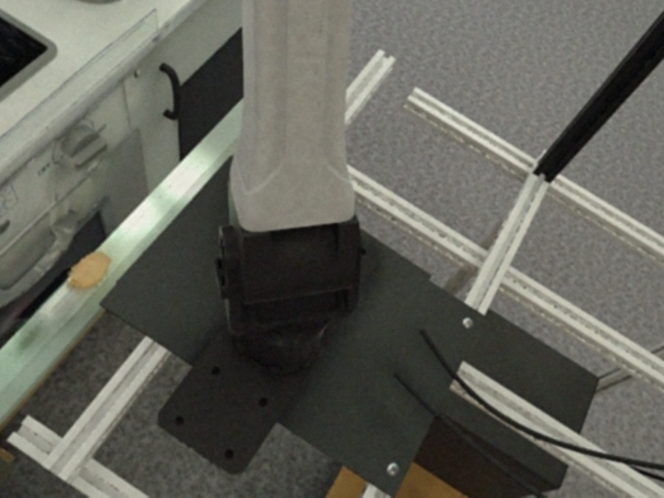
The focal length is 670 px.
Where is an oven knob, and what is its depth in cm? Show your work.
Position in the image: (75, 142)
Endpoints: (64, 164), (96, 131)
Span in the image = sqrt((96 - 64)**2 + (164 - 131)**2) = 46 px
Physical span ~ 4.1 cm
Depth = focal length * physical span / span in the image = 670 * 4.1 / 46 = 59.7 cm
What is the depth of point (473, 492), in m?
0.982
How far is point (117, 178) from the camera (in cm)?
73.8
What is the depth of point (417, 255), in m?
1.304
